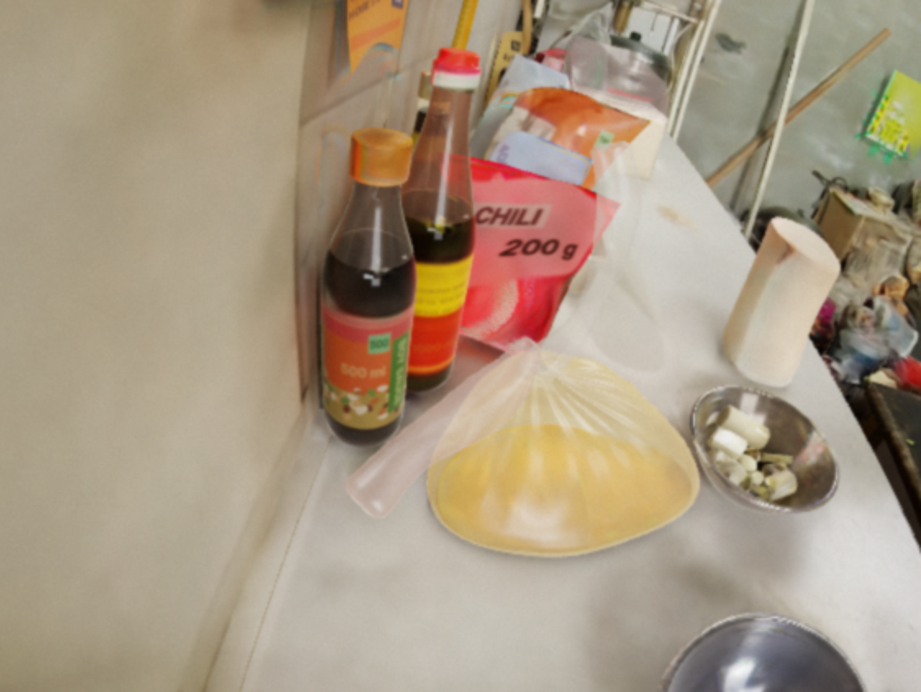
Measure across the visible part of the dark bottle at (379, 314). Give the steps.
Real size ≈ 6.0 cm
Edges: (321, 314), (412, 314)
Size in pixels = 412 - 321 = 91 px
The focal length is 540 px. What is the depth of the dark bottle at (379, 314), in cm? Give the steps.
Distance = focal length · real size / size in pixels = 540 · 6.0 / 91 = 35.6 cm
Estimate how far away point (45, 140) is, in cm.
8.8
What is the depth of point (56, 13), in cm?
7.8
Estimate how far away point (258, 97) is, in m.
0.199
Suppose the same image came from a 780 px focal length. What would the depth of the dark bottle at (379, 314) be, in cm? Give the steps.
Distance = focal length · real size / size in pixels = 780 · 6.0 / 91 = 51.4 cm
